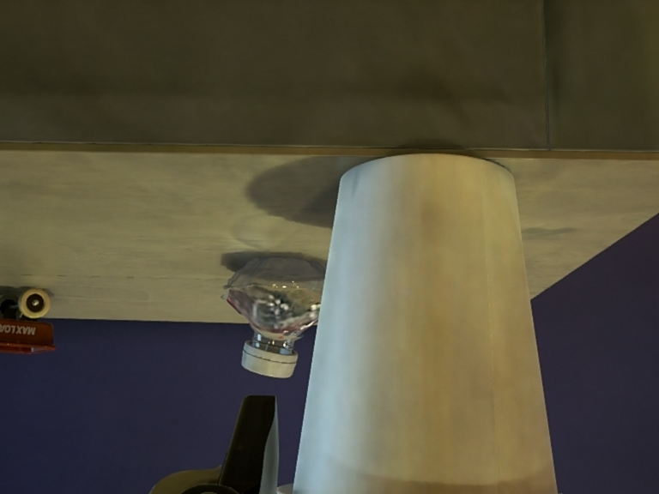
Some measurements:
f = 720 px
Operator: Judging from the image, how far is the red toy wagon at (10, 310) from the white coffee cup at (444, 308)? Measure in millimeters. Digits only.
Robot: 414
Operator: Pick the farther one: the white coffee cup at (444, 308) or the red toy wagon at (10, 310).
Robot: red toy wagon
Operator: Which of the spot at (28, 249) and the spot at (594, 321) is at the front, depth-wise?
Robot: spot at (28, 249)
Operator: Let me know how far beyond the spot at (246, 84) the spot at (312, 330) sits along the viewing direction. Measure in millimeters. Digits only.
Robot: 437
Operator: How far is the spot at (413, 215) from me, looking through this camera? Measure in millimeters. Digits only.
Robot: 213
